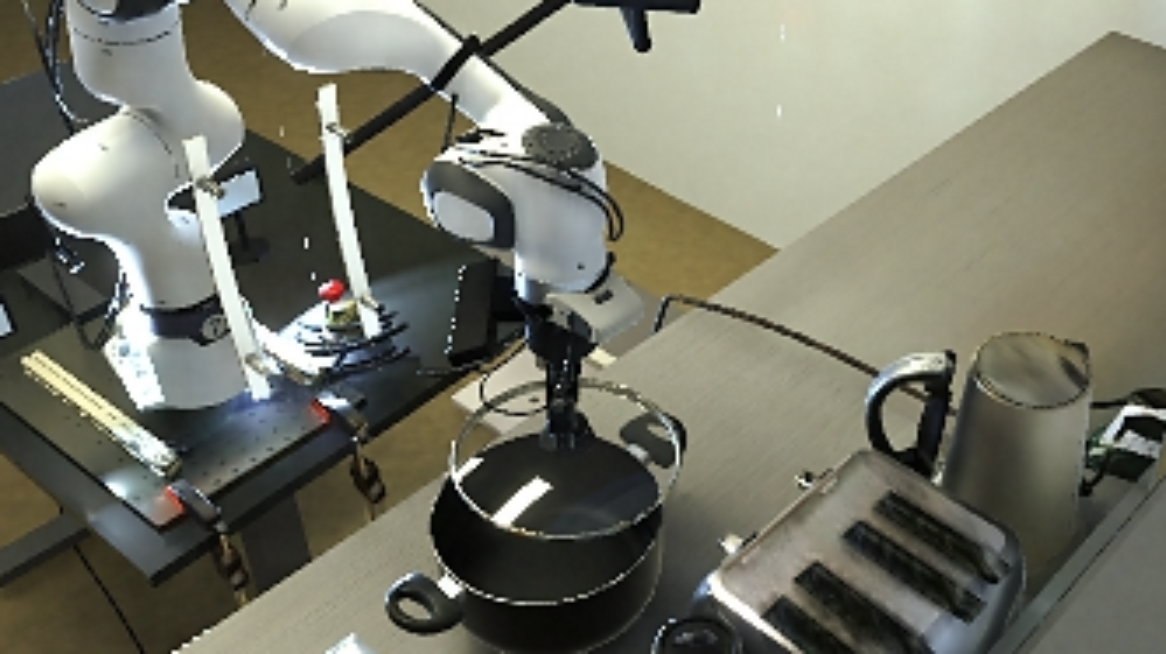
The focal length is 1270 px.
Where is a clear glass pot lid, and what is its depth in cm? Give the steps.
Pixel: (642, 463)
Endpoints: (451, 459), (681, 459)
Apparent size = 681 - 451 = 230 px
Actual size ≈ 24.7 cm
Distance from the camera = focal length * actual size / apparent size = 1270 * 24.7 / 230 = 136.4 cm
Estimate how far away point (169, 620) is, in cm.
249.6
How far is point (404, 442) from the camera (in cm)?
291.0
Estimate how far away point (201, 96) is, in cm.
145.2
